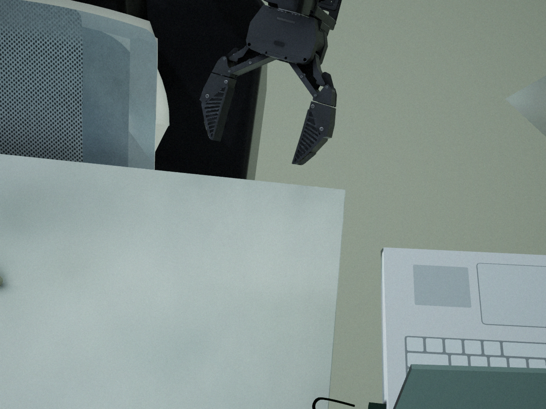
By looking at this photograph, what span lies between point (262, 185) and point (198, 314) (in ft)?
0.671

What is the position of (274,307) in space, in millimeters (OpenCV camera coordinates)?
(1, 121, 1447)

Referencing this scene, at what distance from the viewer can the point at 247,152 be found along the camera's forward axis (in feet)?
6.978

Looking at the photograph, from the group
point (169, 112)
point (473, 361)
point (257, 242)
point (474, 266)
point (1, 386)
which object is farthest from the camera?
point (169, 112)

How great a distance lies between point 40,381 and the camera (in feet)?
4.539

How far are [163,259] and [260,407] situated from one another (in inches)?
9.06

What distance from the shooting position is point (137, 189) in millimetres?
1545

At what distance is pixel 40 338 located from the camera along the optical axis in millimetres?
1416

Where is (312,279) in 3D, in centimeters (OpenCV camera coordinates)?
(4.7, 9.0, 147.1)

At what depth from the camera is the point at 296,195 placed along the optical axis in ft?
5.070

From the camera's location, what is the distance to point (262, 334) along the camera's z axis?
1426 millimetres

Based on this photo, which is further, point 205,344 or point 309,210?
point 309,210

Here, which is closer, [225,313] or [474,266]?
[474,266]

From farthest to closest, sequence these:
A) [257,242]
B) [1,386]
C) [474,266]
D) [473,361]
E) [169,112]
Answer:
[169,112]
[257,242]
[1,386]
[474,266]
[473,361]

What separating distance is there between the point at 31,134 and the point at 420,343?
2.136 feet

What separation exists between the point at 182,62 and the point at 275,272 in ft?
2.794

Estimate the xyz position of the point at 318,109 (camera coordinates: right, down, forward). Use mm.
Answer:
(51, -107, 1384)

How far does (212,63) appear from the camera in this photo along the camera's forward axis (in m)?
2.240

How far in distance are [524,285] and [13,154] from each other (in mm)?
722

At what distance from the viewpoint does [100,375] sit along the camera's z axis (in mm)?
1389

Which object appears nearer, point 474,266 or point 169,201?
point 474,266

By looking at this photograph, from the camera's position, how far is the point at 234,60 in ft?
4.648

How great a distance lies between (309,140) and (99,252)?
0.988ft
